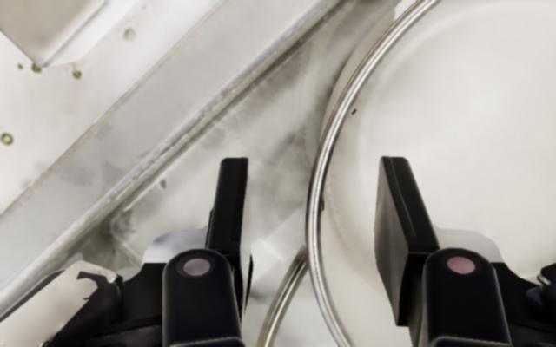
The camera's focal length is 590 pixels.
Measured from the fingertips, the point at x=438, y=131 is 6.1 cm away.
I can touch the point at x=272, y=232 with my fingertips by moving 1.0 cm left, 4.0 cm down and 3.7 cm forward.
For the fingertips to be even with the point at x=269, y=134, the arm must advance 4.5 cm.
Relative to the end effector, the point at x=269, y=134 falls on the left.
